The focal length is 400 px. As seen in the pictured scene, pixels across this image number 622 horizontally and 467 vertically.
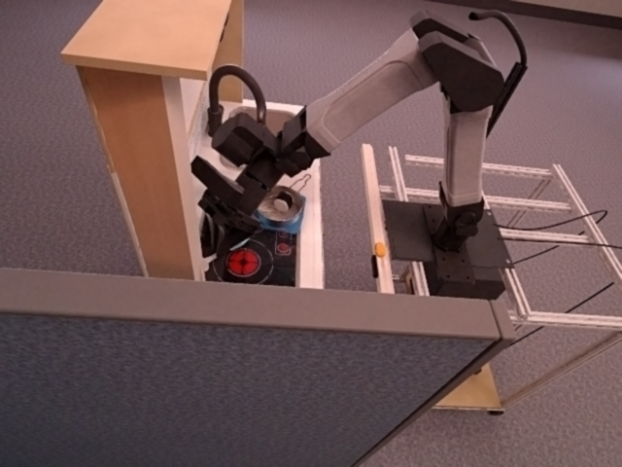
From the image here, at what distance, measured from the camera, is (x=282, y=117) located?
41.06 inches

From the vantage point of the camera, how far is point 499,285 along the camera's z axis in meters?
1.175

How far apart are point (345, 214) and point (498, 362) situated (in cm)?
80.6

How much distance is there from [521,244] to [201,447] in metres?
1.554

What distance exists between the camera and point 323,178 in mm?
1853

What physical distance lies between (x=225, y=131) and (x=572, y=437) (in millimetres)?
1400

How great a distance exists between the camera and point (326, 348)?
41.2cm

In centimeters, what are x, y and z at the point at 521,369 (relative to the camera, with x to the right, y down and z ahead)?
(72.7, 46.9, 137.3)

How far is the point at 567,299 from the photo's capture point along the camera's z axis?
1.596 m

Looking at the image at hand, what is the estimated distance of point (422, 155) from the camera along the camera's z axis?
207.0 cm

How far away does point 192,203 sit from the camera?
47.6 centimetres

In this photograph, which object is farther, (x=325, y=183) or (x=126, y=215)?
(x=325, y=183)

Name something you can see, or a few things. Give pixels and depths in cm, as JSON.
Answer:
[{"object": "blue cloth", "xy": [295, 228], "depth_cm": 78.4}]

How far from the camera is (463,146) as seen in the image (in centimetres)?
59.7

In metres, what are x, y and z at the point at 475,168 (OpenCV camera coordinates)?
(0.262, -0.103, 0.632)

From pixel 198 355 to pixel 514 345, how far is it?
4.413 ft

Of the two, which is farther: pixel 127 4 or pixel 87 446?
pixel 87 446

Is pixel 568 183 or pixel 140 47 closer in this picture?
pixel 140 47
